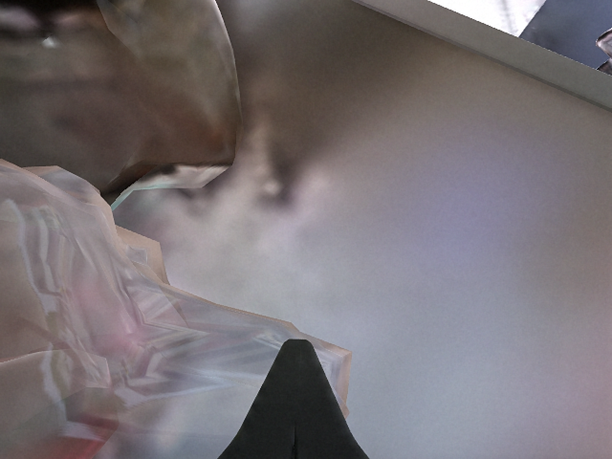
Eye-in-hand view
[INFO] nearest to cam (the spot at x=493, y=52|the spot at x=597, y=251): spot at x=597, y=251
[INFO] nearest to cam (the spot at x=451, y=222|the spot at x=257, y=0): spot at x=451, y=222
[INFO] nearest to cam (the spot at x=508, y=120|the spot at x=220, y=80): spot at x=220, y=80
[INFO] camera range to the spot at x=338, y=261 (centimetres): 19.8
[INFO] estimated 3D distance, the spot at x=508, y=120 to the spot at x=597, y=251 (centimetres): 6.0
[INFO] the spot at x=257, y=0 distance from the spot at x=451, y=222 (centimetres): 13.5
